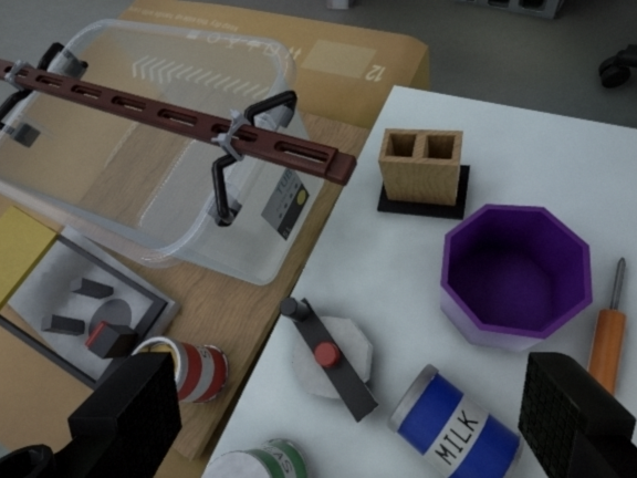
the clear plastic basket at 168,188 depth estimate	47.1 cm.
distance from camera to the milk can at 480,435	21.2 cm.
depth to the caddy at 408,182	30.2 cm.
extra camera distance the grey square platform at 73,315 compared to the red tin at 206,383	9.9 cm.
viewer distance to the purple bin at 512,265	28.3 cm.
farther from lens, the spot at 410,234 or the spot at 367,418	The spot at 410,234.
